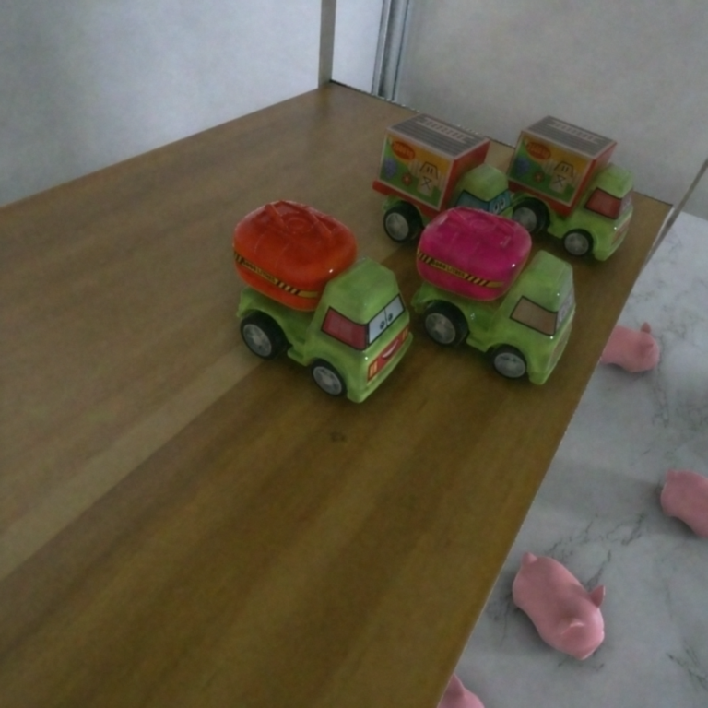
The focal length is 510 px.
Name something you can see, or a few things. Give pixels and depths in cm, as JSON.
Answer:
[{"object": "pink toy", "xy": [626, 342], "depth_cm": 38.5}]

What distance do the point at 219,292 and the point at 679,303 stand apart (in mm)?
463

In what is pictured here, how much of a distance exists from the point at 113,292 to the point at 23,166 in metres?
0.33

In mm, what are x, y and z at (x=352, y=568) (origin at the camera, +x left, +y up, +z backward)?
(0, -44, -106)

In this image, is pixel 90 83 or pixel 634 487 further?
pixel 90 83

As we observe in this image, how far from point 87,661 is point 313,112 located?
25.7cm

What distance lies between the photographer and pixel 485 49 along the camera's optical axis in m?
0.68

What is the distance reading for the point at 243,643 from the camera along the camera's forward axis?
9.4cm

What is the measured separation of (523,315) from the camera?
0.14m

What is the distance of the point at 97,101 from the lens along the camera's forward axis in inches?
16.53

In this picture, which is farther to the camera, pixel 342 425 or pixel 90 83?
pixel 90 83

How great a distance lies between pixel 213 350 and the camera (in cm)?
14.4

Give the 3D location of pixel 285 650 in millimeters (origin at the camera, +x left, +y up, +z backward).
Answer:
(13, -55, -94)

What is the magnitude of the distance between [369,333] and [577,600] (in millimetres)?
198

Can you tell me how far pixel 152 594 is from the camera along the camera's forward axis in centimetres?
9.9

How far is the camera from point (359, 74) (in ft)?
2.36

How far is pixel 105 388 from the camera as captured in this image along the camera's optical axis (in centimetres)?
13.1

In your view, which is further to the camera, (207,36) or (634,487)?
(207,36)
